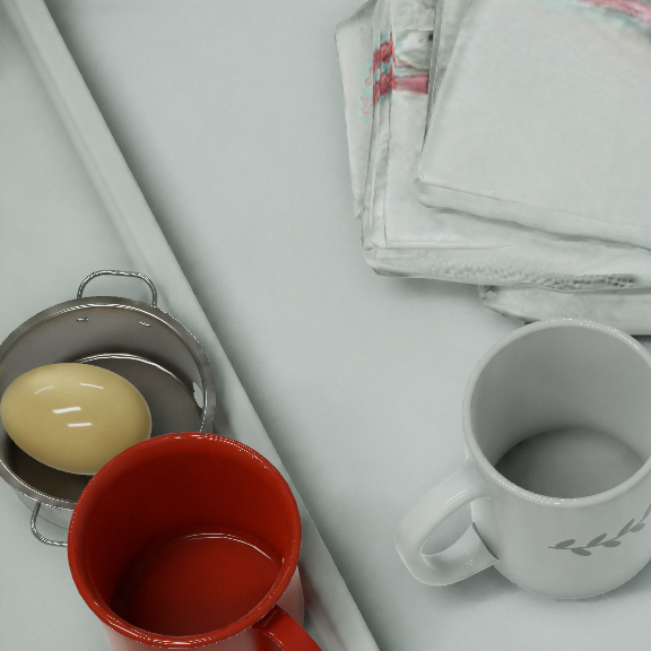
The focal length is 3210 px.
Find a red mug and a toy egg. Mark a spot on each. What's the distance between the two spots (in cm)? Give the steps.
Red mug: pixel (139, 538), depth ≈ 130.8 cm
Toy egg: pixel (66, 425), depth ≈ 130.4 cm
Offset across the image ≈ 5.5 cm
Depth offset = 130.8 − 130.4 = 0.4 cm
Straight-line distance = √(offset across the image² + depth offset²) = √(5.5² + 0.4²) = 5.5 cm
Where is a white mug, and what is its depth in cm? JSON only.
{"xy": [582, 528], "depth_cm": 124.4}
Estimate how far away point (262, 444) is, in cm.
131.5
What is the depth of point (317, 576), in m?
1.287
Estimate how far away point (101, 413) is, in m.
1.305
